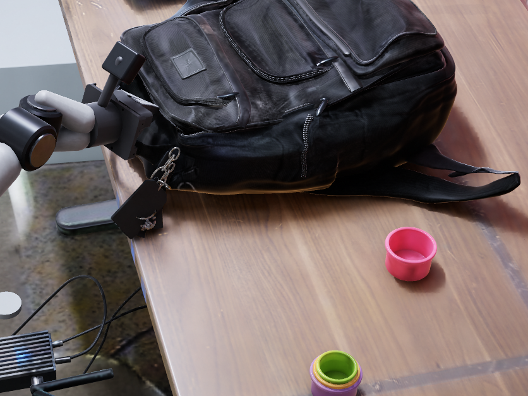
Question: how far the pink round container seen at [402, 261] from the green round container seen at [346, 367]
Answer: 0.2 meters.

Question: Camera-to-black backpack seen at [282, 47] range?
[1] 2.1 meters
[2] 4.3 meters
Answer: 1

